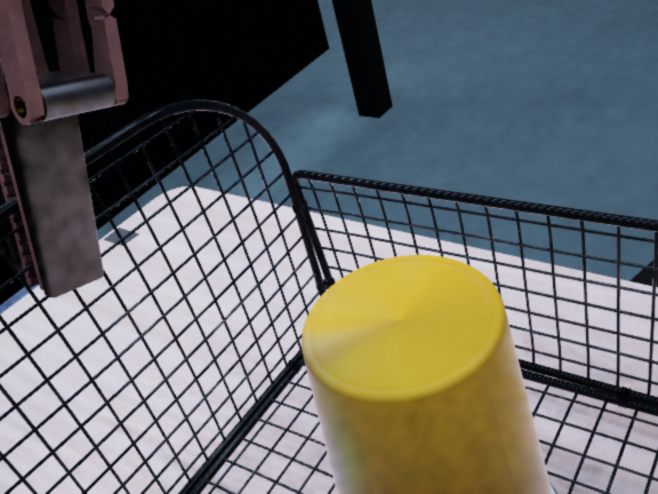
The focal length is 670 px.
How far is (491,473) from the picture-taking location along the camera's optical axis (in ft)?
0.629

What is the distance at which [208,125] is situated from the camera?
176.9 cm

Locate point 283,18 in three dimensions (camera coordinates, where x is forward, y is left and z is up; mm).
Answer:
(1936, 128, 652)

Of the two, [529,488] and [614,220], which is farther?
[614,220]

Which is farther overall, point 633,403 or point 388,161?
point 388,161

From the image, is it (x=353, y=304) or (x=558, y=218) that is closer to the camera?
(x=353, y=304)

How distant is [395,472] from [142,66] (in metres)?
1.531

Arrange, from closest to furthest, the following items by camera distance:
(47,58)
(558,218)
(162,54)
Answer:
(47,58) → (558,218) → (162,54)

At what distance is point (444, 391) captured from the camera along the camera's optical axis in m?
0.171

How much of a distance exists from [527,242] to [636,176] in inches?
13.54

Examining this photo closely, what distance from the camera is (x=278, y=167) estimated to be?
202.7cm

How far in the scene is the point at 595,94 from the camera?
192.3 centimetres

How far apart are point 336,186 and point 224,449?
5.113ft

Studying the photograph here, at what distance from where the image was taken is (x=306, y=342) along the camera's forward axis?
0.643 feet

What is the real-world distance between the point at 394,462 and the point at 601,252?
132.6cm

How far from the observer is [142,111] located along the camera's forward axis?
159.4cm

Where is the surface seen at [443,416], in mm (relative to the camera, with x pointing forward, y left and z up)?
(175, -30, -44)

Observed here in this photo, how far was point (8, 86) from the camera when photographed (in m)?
0.186

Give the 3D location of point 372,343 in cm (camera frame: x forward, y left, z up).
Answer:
(19.0, -1.2, -2.7)

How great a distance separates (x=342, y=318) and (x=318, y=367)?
21mm

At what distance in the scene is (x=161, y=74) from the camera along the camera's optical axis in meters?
1.619

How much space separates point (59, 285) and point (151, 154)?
1467 mm

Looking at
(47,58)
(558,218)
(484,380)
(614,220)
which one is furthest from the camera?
(558,218)
